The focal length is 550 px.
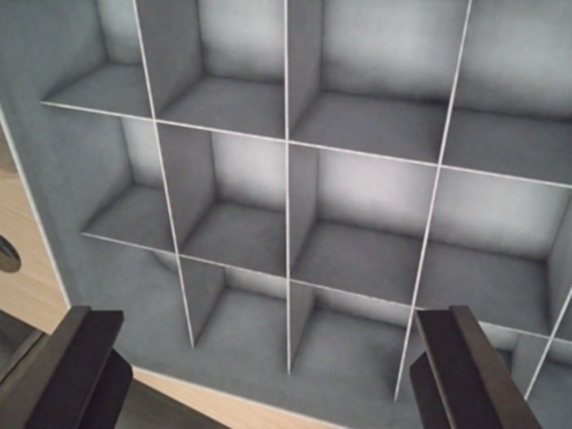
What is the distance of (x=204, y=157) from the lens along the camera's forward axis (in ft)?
0.98

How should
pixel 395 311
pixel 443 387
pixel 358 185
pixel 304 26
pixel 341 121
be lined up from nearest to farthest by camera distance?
pixel 443 387, pixel 304 26, pixel 341 121, pixel 358 185, pixel 395 311

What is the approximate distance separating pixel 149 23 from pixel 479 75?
14.0 centimetres

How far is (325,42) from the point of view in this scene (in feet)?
0.83

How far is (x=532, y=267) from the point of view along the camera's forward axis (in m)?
0.28

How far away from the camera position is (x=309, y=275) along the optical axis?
276mm

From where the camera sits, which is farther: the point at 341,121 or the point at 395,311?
the point at 395,311

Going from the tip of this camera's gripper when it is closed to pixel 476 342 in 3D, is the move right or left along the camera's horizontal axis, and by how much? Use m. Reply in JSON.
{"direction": "right", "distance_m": 0.043}

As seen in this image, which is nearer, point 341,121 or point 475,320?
point 475,320

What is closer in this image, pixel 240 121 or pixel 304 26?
pixel 304 26

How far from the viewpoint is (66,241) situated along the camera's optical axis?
29.7cm

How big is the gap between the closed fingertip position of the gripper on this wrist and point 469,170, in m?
0.11

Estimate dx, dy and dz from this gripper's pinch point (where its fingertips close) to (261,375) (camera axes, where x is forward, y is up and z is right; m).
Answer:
(0.184, -0.067, -0.011)

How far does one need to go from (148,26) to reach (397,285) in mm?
162

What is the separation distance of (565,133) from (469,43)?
55mm

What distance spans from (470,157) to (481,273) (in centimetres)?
8.4

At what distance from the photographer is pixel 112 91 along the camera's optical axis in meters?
0.27

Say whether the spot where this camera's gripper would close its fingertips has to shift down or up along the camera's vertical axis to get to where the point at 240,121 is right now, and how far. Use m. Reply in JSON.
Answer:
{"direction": "up", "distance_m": 0.067}

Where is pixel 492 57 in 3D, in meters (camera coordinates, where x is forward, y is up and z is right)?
(0.232, 0.066, 0.087)

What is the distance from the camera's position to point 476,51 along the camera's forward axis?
233mm

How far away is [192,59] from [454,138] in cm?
12.8

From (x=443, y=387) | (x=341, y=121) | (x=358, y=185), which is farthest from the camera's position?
(x=358, y=185)

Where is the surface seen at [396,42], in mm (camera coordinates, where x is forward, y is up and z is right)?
(241, 75, 48)

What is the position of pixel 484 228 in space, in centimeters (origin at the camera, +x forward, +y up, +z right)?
(28.3, -0.7, 10.1)

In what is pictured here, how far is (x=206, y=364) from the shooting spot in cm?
32.8

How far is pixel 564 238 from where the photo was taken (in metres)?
0.25

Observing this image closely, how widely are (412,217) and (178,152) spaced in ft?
0.41
